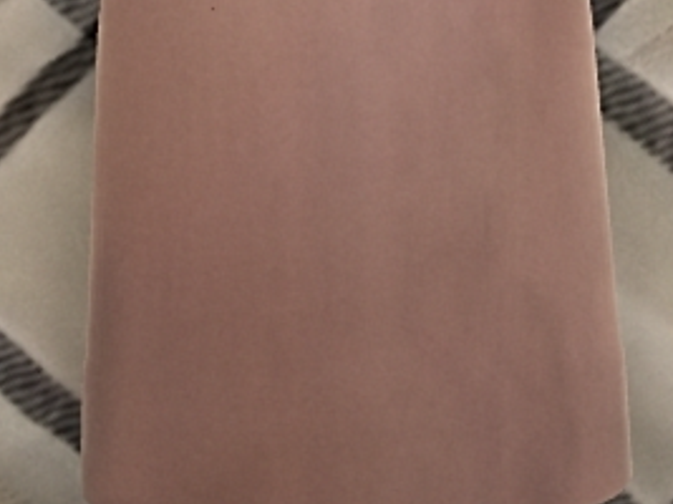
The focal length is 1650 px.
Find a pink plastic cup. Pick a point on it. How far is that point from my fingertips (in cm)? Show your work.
Where the fingertips would meet: pixel (305, 349), depth ≈ 16.9 cm
Pink plastic cup: pixel (381, 137), depth ≈ 19.2 cm
Ahead = object depth - fingertip depth = 19.2 - 16.9 = 2.3 cm
Right of the fingertips ≈ 0.8 cm
Down from the fingertips ≈ -2.2 cm
Total distance = √(ahead² + right² + down²) = √(2.3² + 0.8² + (-2.2)²) = 3.3 cm
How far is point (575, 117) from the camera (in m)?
0.208
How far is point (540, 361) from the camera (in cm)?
19.9
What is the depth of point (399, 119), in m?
0.193
